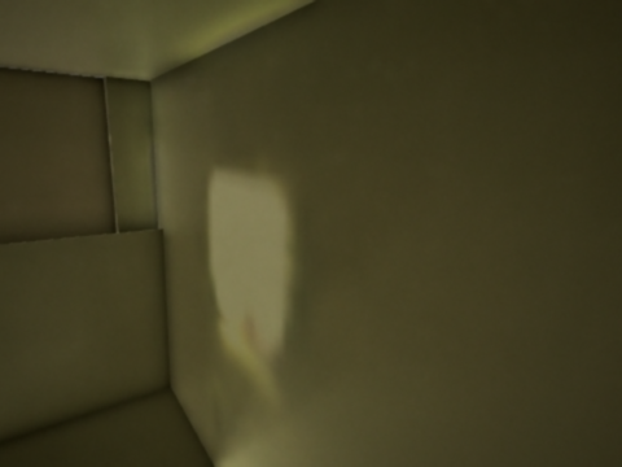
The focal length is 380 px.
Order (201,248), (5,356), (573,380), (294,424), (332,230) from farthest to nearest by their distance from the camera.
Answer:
(5,356)
(201,248)
(294,424)
(332,230)
(573,380)

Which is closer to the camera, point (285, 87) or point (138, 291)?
point (285, 87)

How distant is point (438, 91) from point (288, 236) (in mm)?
84

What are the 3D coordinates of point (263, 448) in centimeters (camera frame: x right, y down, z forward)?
(-2.6, 11.6, 20.1)

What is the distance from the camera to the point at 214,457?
0.271m

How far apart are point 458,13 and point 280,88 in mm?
79

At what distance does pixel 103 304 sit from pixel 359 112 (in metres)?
0.282

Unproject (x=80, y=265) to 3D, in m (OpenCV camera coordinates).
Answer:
(-0.183, 0.025, 0.287)

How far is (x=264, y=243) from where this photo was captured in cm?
17.7

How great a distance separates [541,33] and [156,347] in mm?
354

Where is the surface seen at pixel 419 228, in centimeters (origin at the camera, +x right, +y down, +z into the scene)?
(2.9, -0.1, 10.5)

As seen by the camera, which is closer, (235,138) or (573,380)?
(573,380)

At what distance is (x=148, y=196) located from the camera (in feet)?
1.066

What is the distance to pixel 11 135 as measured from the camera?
0.876 feet

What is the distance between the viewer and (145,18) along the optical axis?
0.492 feet

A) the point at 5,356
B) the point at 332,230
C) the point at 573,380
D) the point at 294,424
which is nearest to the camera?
the point at 573,380

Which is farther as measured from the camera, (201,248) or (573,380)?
(201,248)

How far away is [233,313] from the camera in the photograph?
215 millimetres

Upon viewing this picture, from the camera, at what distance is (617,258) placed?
0.072 metres

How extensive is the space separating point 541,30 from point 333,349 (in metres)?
0.112

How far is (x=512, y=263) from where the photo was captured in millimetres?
86

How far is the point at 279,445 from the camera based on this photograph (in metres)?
0.186

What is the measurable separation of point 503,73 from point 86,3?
0.468ft
